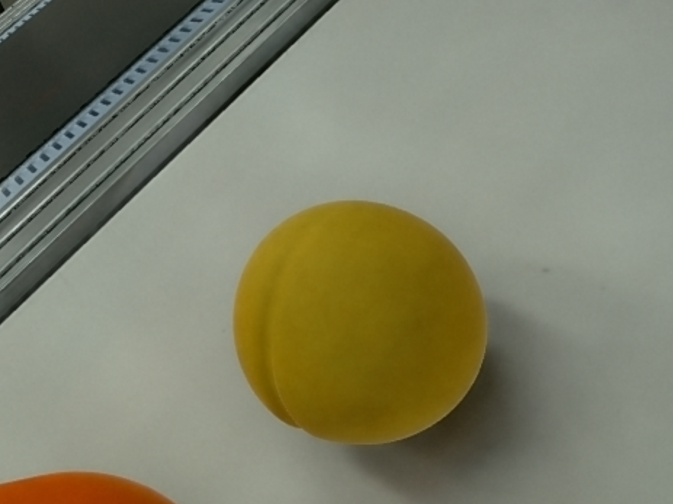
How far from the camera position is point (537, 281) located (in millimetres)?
171

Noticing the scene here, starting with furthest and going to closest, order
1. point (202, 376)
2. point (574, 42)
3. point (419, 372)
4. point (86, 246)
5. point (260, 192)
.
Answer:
point (86, 246) > point (260, 192) > point (574, 42) > point (202, 376) > point (419, 372)

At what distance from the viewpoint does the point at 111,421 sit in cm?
21.6

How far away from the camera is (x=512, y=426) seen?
0.482 feet

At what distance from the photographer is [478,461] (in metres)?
0.145

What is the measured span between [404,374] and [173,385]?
11.7cm

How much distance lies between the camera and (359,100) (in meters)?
0.276

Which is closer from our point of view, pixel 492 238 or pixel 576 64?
pixel 492 238

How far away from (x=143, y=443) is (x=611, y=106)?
189 mm

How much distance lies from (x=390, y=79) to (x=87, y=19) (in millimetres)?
425

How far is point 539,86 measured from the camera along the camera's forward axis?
0.225 metres

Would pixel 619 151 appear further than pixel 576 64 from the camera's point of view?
No

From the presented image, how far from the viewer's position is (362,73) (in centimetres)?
29.1

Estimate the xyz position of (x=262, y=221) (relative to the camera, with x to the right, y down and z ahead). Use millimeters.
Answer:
(-30, -12, 252)

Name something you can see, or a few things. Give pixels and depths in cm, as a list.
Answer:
- yellow round fruit (333,349): 12.0 cm

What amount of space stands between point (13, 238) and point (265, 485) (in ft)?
0.835

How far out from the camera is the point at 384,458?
158mm

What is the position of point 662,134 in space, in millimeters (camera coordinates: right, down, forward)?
(98, -35, 184)
